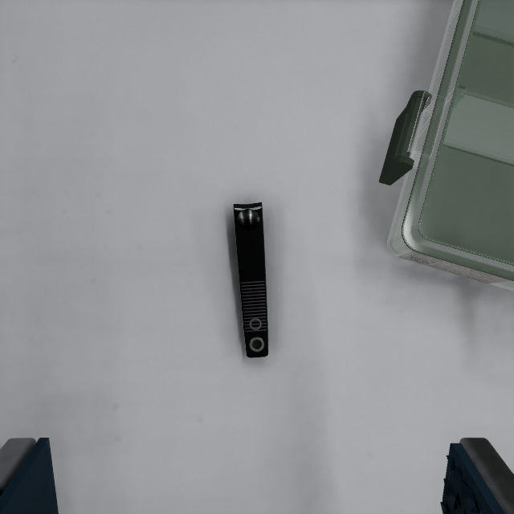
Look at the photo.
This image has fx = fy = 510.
Say how far the tool tip is from the point at [507, 369].
a. 7.9 centimetres b. 12.5 centimetres c. 19.8 centimetres
Answer:
b.
The metal nail clipper near [259, 323] is how far from the camera?
a. 18.4 centimetres b. 36.8 centimetres
Answer:
a.
How big is the gap between the gripper tips and the point at [267, 491]?
a. 8.4 centimetres b. 4.8 centimetres
Answer:
a.
how far to the point at [316, 319] from gripper tips in each direction
a. right: 2.4 centimetres, then up: 0.1 centimetres, then forward: 8.5 centimetres b. left: 2.4 centimetres, then up: 0.1 centimetres, then forward: 8.5 centimetres
Answer:
a.
Relative to the gripper, how far over to the left or right is the metal nail clipper near [259, 323], in cm?
Answer:
Right: 0.3 centimetres
